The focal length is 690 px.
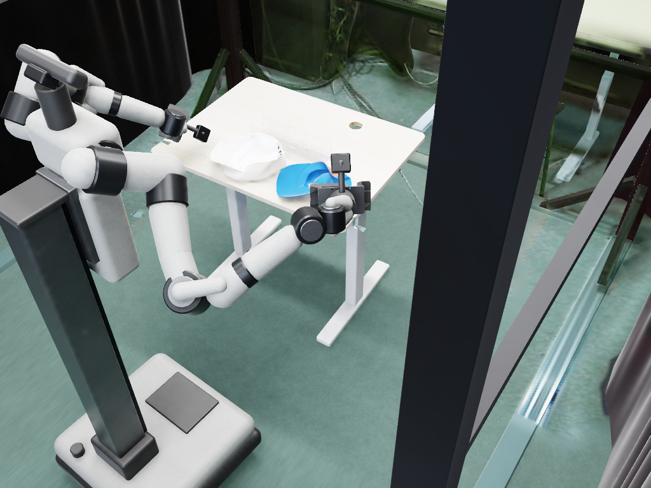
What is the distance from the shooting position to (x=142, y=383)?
7.626ft

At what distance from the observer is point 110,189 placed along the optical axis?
1.352 metres

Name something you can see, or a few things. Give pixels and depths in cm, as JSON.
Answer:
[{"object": "white cap", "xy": [239, 151], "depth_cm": 237.9}, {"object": "clear slotted rack", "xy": [298, 142], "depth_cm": 234.5}]

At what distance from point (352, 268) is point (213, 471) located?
91.6 centimetres

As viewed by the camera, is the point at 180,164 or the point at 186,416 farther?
the point at 186,416

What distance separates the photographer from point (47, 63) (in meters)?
1.315

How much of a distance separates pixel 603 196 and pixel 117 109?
1.238 meters

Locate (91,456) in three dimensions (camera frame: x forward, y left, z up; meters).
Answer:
(2.132, 0.725, -0.659)

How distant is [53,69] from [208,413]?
1291 mm

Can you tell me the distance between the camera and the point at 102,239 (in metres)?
1.540

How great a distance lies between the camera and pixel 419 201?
2.391m

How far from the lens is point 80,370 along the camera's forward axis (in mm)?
1730

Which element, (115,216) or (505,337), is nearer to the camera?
(505,337)

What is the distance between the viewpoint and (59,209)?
1.445 metres

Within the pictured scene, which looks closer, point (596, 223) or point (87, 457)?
point (596, 223)

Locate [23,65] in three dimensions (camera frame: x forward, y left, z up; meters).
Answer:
(1.475, 0.647, 0.383)

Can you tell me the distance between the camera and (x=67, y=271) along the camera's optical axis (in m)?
1.538

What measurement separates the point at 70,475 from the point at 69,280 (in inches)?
37.75
